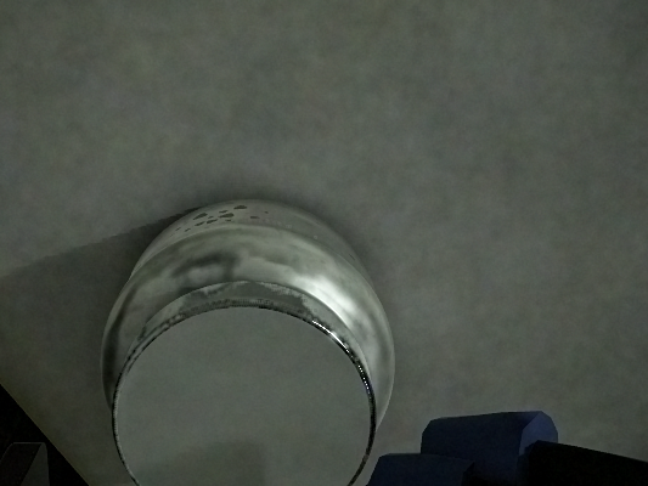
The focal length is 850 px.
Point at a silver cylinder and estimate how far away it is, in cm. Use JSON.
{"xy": [275, 419], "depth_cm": 20.3}
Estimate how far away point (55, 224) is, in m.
0.255
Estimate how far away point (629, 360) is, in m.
0.270
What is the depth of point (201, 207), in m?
0.254
